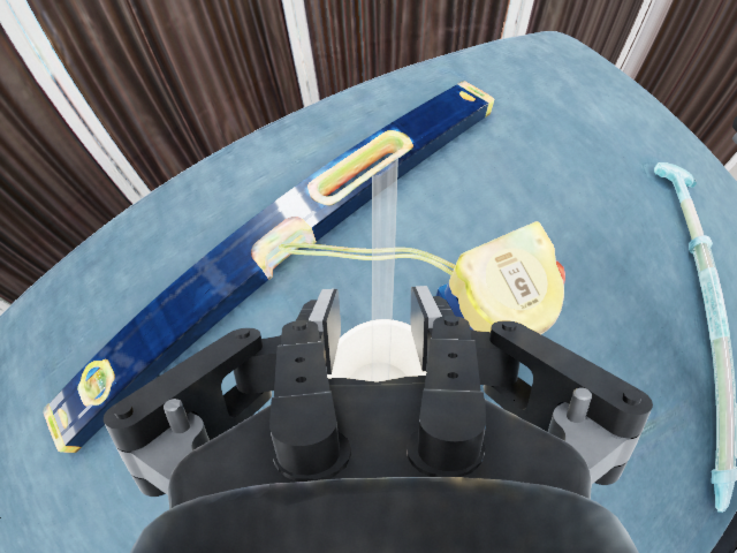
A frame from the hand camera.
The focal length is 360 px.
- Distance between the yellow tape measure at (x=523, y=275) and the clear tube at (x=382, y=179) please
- About 4.3 inches, straight-line.
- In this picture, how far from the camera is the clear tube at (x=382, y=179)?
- Maybe 5.5 inches.
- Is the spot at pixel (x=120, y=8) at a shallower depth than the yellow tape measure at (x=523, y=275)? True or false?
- false
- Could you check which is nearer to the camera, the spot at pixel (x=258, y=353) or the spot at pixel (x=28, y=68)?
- That would be the spot at pixel (x=258, y=353).
